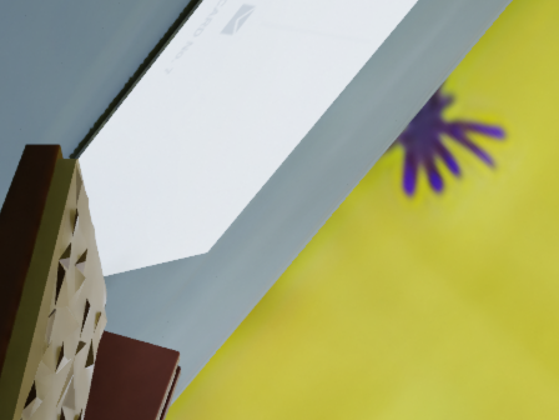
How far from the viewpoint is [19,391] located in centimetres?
10.5

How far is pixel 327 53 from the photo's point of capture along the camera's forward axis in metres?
0.268

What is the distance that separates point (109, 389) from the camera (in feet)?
0.866

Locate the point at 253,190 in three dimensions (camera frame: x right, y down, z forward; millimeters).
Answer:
(-6, -5, 306)

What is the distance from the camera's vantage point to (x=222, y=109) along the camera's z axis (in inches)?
9.72

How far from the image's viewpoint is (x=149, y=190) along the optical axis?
0.251 metres

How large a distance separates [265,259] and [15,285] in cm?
27.1

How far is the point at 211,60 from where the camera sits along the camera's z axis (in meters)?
0.224

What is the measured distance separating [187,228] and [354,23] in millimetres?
64

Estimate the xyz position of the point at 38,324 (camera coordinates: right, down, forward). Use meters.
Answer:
(-0.022, 0.010, 0.110)

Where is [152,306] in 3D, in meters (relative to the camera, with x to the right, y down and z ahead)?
(-0.034, 0.026, 0.328)

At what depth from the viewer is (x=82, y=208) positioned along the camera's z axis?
0.126 metres

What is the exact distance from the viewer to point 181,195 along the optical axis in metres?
0.269

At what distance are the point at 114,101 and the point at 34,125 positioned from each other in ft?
0.063

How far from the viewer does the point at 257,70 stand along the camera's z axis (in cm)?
24.5
